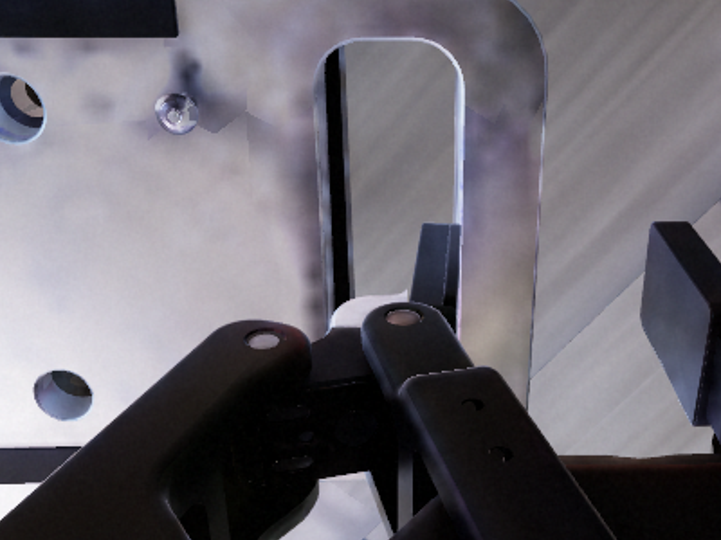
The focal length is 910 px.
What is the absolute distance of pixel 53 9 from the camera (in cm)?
19.0

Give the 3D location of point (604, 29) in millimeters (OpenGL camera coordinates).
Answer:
(248, 244, -917)

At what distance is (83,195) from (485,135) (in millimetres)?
90

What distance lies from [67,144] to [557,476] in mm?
150

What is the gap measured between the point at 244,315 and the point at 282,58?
6.1 centimetres

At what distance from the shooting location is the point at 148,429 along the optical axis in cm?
10.2

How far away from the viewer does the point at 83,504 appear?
0.295 feet

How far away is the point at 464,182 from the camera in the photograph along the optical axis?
201 millimetres

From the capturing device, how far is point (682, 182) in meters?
0.974

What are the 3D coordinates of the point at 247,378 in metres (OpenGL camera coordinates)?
(-0.014, -0.013, -0.112)

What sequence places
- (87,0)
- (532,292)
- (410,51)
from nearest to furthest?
(87,0)
(532,292)
(410,51)

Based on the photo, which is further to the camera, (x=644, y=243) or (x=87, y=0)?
(x=644, y=243)

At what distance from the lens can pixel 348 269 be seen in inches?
9.18

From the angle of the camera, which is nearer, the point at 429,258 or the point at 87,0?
the point at 429,258

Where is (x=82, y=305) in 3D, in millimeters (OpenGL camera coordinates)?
(-65, -8, -217)

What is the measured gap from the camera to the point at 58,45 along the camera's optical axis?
0.636 ft

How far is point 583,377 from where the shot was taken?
1.071 metres

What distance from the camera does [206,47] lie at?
19.3cm

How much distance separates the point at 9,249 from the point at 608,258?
2.877 feet

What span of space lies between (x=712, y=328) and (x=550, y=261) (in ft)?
2.953

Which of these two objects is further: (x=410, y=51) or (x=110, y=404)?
(x=410, y=51)

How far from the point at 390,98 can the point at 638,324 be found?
0.391 metres

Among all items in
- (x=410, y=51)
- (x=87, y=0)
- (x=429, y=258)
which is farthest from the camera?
(x=410, y=51)
